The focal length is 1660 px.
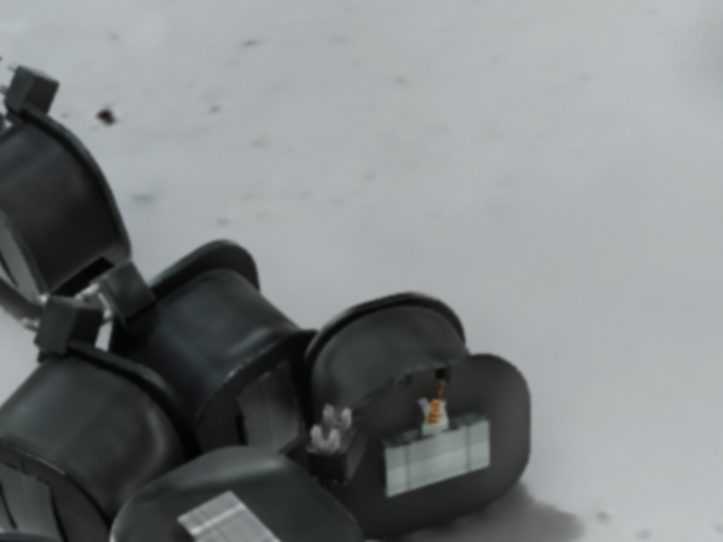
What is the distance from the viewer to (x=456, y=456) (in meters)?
0.25

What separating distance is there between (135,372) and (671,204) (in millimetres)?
130

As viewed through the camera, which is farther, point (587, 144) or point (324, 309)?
point (587, 144)

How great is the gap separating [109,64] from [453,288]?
0.380ft

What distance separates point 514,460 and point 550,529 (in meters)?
0.01

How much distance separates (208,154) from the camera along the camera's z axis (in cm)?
35.3

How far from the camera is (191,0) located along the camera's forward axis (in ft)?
1.33

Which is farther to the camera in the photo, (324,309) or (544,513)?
(324,309)

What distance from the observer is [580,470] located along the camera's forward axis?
27.4cm

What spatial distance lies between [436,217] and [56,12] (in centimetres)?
12.8

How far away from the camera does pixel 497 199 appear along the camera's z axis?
33.5 centimetres

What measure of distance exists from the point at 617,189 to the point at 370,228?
0.05 meters

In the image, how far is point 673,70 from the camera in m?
0.37

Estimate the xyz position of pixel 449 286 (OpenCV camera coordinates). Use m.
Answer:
(0.017, 0.003, 0.314)

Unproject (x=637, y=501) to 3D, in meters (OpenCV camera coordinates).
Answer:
(0.044, 0.037, 0.268)

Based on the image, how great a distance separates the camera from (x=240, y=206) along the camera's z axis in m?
0.34

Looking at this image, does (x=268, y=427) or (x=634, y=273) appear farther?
(x=634, y=273)

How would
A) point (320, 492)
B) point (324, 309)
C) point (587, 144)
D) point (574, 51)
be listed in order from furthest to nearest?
point (574, 51), point (587, 144), point (324, 309), point (320, 492)

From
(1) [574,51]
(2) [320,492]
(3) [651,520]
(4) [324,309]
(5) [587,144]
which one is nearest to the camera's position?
(2) [320,492]

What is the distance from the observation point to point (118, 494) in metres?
0.24

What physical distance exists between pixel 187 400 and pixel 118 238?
6.3cm

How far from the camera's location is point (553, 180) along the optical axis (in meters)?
0.34

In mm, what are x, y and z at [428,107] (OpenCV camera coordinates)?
(15, -36, 363)
